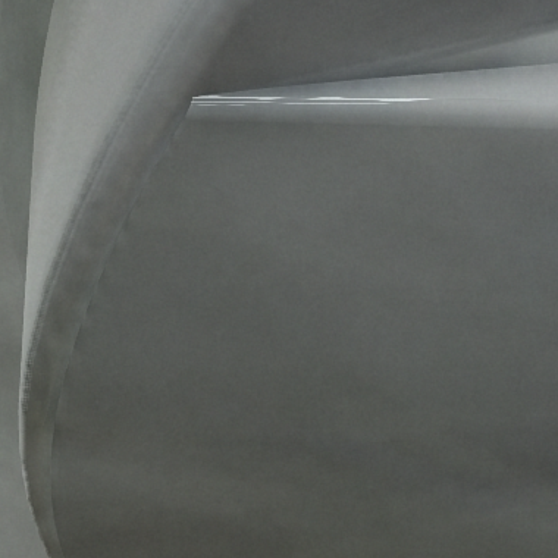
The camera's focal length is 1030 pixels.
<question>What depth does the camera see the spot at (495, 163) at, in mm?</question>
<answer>Approx. 74 mm</answer>
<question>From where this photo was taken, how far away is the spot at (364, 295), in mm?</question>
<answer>Approx. 86 mm</answer>
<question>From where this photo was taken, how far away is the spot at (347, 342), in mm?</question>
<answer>Approx. 92 mm</answer>
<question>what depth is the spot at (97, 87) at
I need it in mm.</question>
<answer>Approx. 80 mm</answer>
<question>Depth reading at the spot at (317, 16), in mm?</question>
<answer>Approx. 65 mm</answer>
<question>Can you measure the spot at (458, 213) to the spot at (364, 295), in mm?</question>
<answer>Approx. 12 mm</answer>
